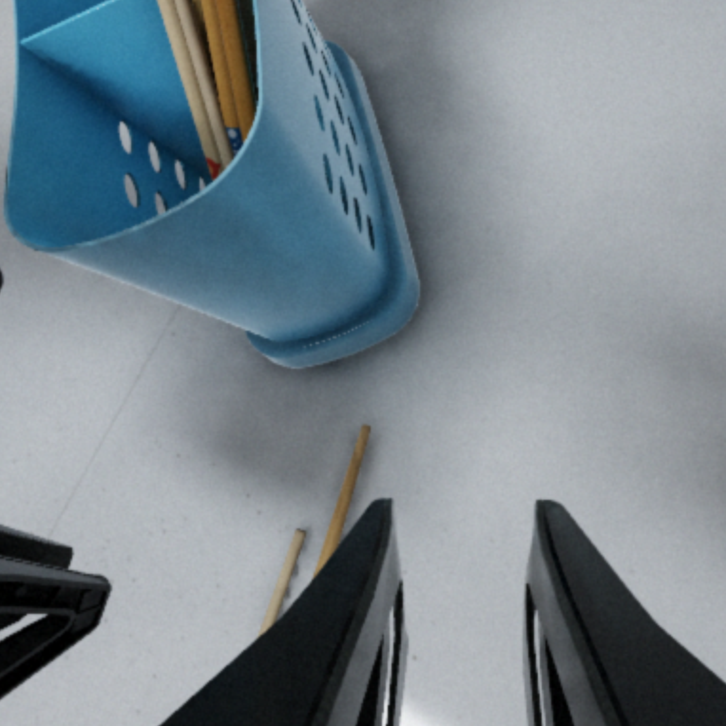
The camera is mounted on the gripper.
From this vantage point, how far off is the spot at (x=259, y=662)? 67mm
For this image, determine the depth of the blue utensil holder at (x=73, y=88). 241mm
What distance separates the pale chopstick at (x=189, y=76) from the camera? 221mm
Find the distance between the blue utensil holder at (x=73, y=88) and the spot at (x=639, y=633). 251mm
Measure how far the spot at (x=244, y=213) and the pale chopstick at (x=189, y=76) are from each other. 71mm
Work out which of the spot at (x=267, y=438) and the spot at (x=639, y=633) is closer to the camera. The spot at (x=639, y=633)
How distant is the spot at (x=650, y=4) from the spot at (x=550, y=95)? 65mm
